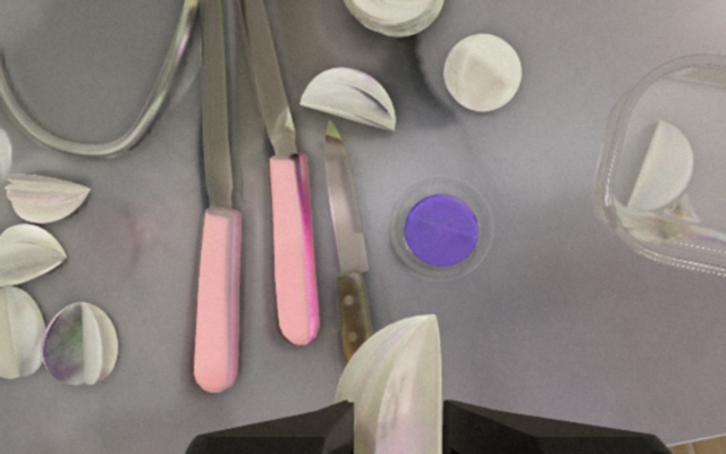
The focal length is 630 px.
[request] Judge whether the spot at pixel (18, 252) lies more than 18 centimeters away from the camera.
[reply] yes
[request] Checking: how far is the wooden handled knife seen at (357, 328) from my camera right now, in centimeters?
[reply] approx. 36.5 centimeters
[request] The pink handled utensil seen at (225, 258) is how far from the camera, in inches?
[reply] approx. 14.5 inches
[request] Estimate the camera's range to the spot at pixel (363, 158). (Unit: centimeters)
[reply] approx. 36.9 centimeters
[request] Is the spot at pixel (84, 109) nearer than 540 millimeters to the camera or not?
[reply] yes
